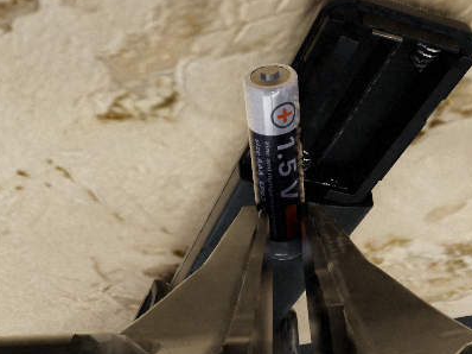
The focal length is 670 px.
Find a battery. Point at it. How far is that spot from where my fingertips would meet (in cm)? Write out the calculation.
Where the fingertips would meet: at (280, 201), depth ≈ 14.2 cm
Battery: at (281, 152), depth ≈ 12.8 cm
Ahead = object depth - fingertip depth = 12.8 - 14.2 = -1.4 cm
Right of the fingertips ≈ 0.0 cm
Down from the fingertips ≈ -1.2 cm
Straight-line distance = sqrt(ahead^2 + right^2 + down^2) = sqrt((-1.4)^2 + 0.0^2 + (-1.2)^2) = 1.8 cm
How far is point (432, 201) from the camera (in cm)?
19.7
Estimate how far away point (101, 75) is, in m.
0.159
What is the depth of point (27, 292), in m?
0.228
